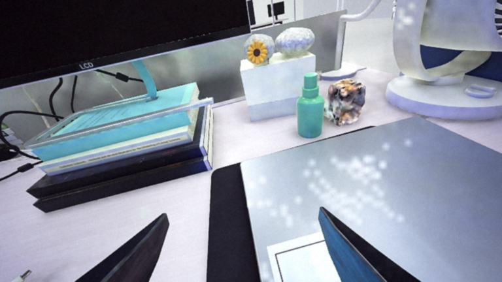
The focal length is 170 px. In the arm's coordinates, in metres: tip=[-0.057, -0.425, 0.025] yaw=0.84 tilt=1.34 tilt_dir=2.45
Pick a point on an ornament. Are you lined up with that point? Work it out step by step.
Ornament: at (254, 44)
Going straight down, the gripper lands at: (263, 272)
Gap right in the picture ≈ 0.028 m, after correcting for the viewing angle (in raw pixels, the point is left of the landing spot)
Gap up in the picture ≈ 0.290 m
Picture right, in the arm's axes = (cos(yaw), sin(yaw)) = (cos(0.84), sin(0.84)) = (0.667, 0.745)
Picture up, in the arm's axes = (-sin(yaw), cos(yaw)) = (-0.745, 0.667)
Move = gap right × picture right + gap up × picture up = 0.028 × (0.667, 0.745) + 0.290 × (-0.745, 0.667) = (-0.197, 0.214) m
Target = tip + move = (-0.057, -0.425) + (-0.197, 0.214) = (-0.254, -0.211) m
Length of the move = √((-0.197)² + 0.214²) = 0.291 m
Lined up (within 0.02 m)? 0.291 ≥ 0.02, so no
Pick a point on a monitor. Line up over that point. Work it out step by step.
Monitor: at (95, 31)
Going straight down, the gripper lands at: (263, 272)
Gap right in the picture ≈ -0.202 m
Gap up in the picture ≈ 0.249 m
Picture right, in the arm's axes = (cos(yaw), sin(yaw)) = (cos(0.84), sin(0.84)) = (0.667, 0.745)
Picture up, in the arm's axes = (-sin(yaw), cos(yaw)) = (-0.745, 0.667)
Move = gap right × picture right + gap up × picture up = -0.202 × (0.667, 0.745) + 0.249 × (-0.745, 0.667) = (-0.320, 0.016) m
Target = tip + move = (-0.057, -0.425) + (-0.320, 0.016) = (-0.377, -0.409) m
Length of the move = √((-0.320)² + 0.016²) = 0.320 m
Lined up before the move (within 0.02 m)? 0.320 ≥ 0.02, so no
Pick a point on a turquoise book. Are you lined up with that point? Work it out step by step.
Turquoise book: at (167, 125)
Going straight down, the gripper lands at: (263, 272)
Gap right in the picture ≈ -0.144 m
Gap up in the picture ≈ 0.204 m
Picture right, in the arm's axes = (cos(yaw), sin(yaw)) = (cos(0.84), sin(0.84)) = (0.667, 0.745)
Picture up, in the arm's axes = (-sin(yaw), cos(yaw)) = (-0.745, 0.667)
Move = gap right × picture right + gap up × picture up = -0.144 × (0.667, 0.745) + 0.204 × (-0.745, 0.667) = (-0.248, 0.029) m
Target = tip + move = (-0.057, -0.425) + (-0.248, 0.029) = (-0.305, -0.396) m
Length of the move = √((-0.248)² + 0.029²) = 0.250 m
Lined up (within 0.02 m)? 0.250 ≥ 0.02, so no
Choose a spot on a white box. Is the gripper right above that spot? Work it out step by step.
White box: at (272, 113)
Going straight down, the gripper lands at: (263, 272)
Gap right in the picture ≈ 0.045 m
Gap up in the picture ≈ 0.306 m
Picture right, in the arm's axes = (cos(yaw), sin(yaw)) = (cos(0.84), sin(0.84)) = (0.667, 0.745)
Picture up, in the arm's axes = (-sin(yaw), cos(yaw)) = (-0.745, 0.667)
Move = gap right × picture right + gap up × picture up = 0.045 × (0.667, 0.745) + 0.306 × (-0.745, 0.667) = (-0.198, 0.238) m
Target = tip + move = (-0.057, -0.425) + (-0.198, 0.238) = (-0.255, -0.187) m
Length of the move = √((-0.198)² + 0.238²) = 0.310 m
Lined up (within 0.02 m)? 0.310 ≥ 0.02, so no
